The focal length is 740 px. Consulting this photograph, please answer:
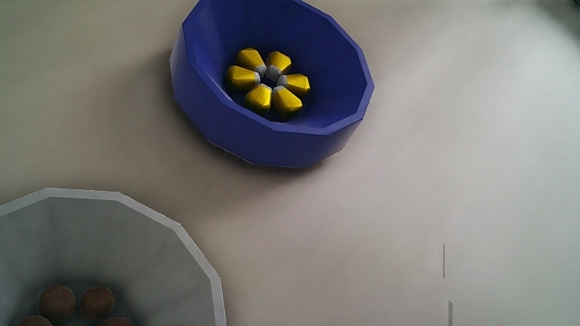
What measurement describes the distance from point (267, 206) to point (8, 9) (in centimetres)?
9.4

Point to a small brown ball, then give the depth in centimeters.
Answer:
(58, 302), 15.5 centimeters

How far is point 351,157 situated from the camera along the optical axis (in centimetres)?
22.8

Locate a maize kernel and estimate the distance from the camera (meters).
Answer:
(292, 103), 0.217 meters

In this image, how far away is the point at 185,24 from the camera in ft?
0.679

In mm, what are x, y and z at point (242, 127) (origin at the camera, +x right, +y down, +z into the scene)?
(-13, -10, 197)

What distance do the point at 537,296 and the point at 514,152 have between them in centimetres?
5.8

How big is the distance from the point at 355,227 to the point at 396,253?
0.045 feet

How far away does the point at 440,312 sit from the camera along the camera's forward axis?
20.4 centimetres

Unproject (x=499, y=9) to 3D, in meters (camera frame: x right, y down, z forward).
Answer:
(0.089, -0.066, 0.314)

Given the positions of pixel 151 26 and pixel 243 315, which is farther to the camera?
pixel 151 26

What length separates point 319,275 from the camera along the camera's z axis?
0.644 ft

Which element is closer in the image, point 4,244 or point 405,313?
point 4,244

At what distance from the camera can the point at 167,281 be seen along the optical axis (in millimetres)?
163

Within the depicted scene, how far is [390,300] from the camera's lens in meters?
0.200

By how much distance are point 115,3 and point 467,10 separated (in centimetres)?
14.8

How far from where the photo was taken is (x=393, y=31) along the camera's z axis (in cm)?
27.6

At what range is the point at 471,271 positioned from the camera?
21.7 centimetres

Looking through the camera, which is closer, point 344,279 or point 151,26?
point 344,279
